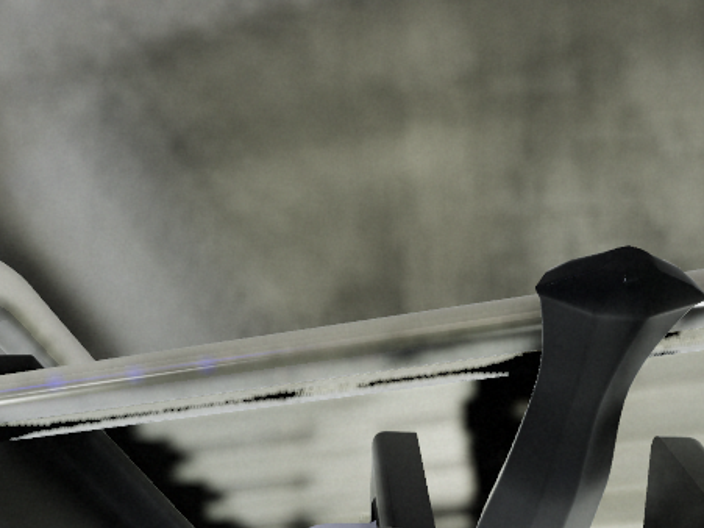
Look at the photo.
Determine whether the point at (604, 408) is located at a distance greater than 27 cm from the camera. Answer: No.
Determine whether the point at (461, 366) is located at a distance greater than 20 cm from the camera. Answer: No.
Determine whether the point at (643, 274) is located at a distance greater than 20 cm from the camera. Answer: No.
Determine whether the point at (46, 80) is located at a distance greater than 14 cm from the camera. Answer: Yes.
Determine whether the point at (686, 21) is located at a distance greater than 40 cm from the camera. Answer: No.
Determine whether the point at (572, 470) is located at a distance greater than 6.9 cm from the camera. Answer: Yes.
